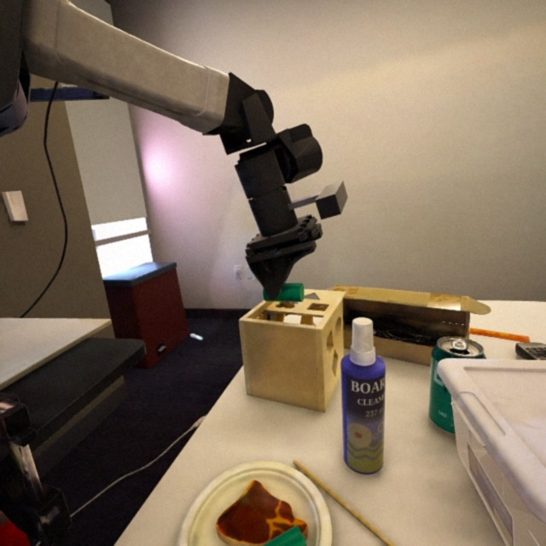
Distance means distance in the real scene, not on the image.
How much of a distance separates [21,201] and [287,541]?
1464 millimetres

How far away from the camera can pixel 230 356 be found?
218.3 centimetres

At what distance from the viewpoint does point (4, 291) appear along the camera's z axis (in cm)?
117.6

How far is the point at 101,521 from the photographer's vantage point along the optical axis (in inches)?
43.65

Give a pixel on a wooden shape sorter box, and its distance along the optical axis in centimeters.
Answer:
(275, 374), 50.3 centimeters

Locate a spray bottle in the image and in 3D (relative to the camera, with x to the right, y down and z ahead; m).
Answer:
[363, 388], at (0.099, 0.127, 0.343)

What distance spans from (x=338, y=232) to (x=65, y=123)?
1788 millimetres

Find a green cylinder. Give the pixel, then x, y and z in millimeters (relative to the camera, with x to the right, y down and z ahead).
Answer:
[291,294], at (28, 33, 475)

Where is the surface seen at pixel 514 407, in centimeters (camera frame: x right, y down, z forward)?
(23.3, 13.0, 30.0)

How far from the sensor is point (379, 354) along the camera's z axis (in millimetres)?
631

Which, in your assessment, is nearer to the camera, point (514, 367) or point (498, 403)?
point (498, 403)

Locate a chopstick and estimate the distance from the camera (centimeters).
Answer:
(339,501), 34.1 centimeters

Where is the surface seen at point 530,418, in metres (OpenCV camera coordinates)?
(0.236, 0.133, 0.285)

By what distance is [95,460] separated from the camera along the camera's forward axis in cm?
137.9

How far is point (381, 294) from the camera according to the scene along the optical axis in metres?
0.62

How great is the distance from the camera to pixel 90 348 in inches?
17.03

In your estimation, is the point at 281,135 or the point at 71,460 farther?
the point at 71,460

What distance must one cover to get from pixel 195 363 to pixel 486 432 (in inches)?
80.17

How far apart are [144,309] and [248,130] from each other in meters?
1.93

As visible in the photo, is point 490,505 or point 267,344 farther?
point 267,344

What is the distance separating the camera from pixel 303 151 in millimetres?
425
